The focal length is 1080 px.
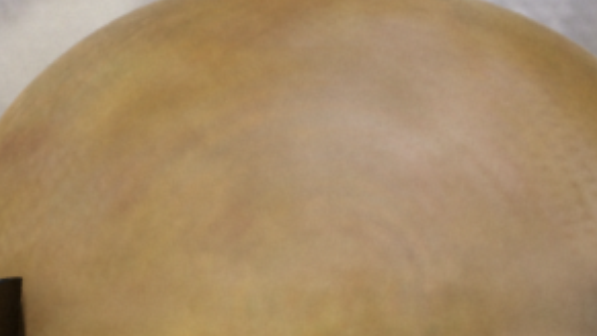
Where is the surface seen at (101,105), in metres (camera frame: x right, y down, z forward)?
(-0.026, -0.008, 0.143)

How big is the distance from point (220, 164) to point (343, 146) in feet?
0.049

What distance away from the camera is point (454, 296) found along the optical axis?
12.2 centimetres

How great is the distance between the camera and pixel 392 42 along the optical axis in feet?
0.462

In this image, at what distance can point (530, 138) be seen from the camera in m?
0.134

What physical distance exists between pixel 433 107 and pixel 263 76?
0.022 metres

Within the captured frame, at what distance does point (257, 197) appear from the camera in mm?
127

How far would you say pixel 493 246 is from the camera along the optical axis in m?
0.124

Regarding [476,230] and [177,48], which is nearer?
[476,230]

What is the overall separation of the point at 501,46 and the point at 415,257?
0.123ft

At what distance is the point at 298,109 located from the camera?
0.134 meters

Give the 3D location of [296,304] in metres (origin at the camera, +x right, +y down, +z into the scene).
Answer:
(0.000, 0.015, 0.121)

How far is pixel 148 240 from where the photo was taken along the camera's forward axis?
128mm

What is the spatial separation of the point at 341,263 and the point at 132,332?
0.026 meters

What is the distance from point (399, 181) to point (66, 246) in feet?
0.135

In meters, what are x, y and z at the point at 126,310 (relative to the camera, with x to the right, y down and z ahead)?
(-0.020, 0.016, 0.126)

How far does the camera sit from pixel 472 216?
0.126m

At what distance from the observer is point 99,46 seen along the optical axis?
0.508 ft
